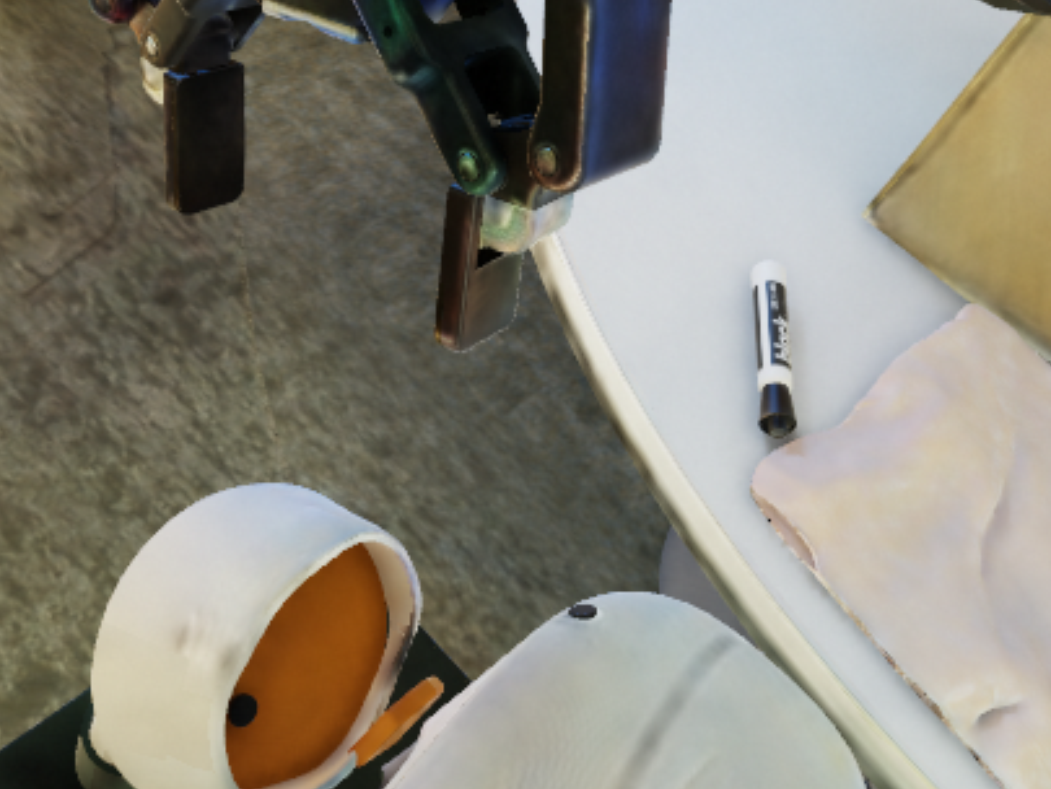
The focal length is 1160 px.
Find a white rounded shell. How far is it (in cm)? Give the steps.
Location: (208, 686)
Edges: (103, 759), (402, 546)
Apparent size = sqrt((402 - 103)^2 + (759 - 546)^2) = 367 px
Physical size: about 10.0 cm
Distance from the camera = focal length * physical size / apparent size = 1160 * 10.0 / 367 = 31.6 cm
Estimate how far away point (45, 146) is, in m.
1.565
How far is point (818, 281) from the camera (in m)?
0.708
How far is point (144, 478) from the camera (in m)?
1.291
